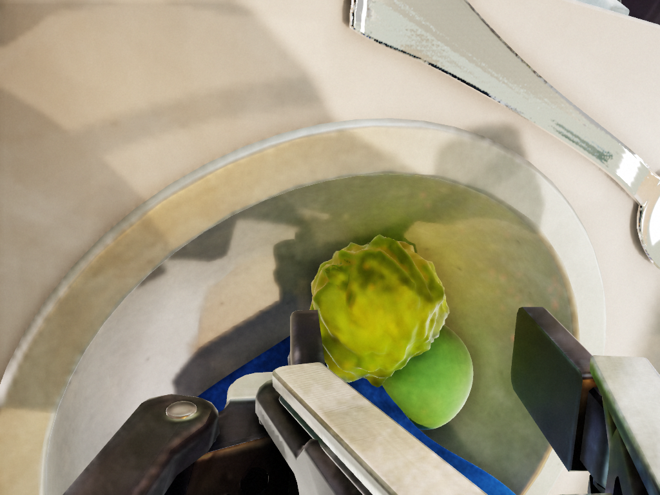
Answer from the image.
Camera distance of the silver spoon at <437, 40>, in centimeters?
The depth is 14.5 cm.

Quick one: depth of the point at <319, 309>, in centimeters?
I'd estimate 20.2 cm.

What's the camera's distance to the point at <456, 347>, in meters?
Roughly 0.217 m.

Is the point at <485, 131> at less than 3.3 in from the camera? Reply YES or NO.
NO.

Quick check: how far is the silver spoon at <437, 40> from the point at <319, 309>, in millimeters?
Around 87 mm, point to point.

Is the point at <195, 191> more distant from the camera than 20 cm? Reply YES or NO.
NO.

